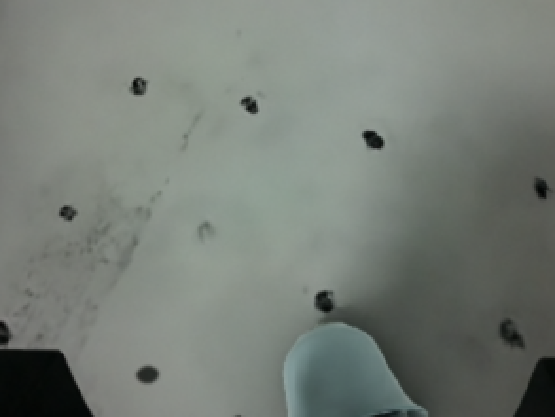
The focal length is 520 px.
- the surface at (269, 253) observed depth: 25.3 centimeters.
- the surface at (332, 184) depth estimate: 25.8 centimeters.
- sensor-to-surface at (521, 372) distance: 21.9 centimeters.
- depth at the surface at (116, 120): 28.9 centimeters.
- the surface at (262, 150) range from camera: 27.0 centimeters.
- true distance the surface at (262, 150) to the surface at (269, 253): 5.4 centimeters.
